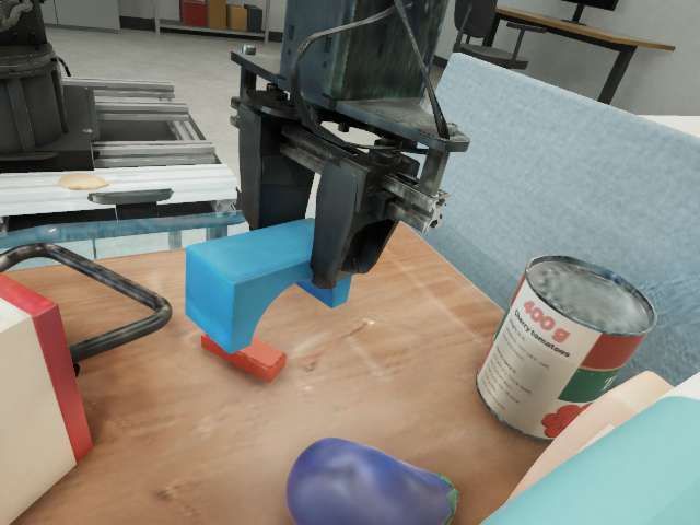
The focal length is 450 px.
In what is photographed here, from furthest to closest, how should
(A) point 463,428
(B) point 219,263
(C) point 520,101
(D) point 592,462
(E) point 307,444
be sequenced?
(C) point 520,101, (A) point 463,428, (E) point 307,444, (B) point 219,263, (D) point 592,462

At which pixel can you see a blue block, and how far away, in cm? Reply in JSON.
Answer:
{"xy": [230, 302], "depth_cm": 14.1}

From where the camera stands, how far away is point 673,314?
291 mm

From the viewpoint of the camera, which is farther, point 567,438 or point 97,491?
point 97,491

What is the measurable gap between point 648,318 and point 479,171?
0.217m

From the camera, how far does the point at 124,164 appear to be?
1.470 feet

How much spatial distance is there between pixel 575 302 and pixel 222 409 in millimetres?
186

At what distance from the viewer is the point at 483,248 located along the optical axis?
40.2cm

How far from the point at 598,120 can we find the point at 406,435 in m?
0.265

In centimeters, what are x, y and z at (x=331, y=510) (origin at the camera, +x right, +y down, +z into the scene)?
(-0.7, 9.2, 16.7)

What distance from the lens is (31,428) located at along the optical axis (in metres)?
0.166

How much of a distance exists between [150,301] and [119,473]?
0.080m

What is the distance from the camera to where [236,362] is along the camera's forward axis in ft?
0.835

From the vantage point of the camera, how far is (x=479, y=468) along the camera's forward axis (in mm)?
228

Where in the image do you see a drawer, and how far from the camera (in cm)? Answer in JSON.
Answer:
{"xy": [32, 375], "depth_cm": 15.8}

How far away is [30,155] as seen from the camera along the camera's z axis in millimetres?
358

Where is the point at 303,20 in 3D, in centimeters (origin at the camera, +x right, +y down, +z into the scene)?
(-1.3, -7.0, 13.1)

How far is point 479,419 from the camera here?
25.4 cm

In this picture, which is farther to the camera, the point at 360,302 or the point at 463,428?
the point at 360,302
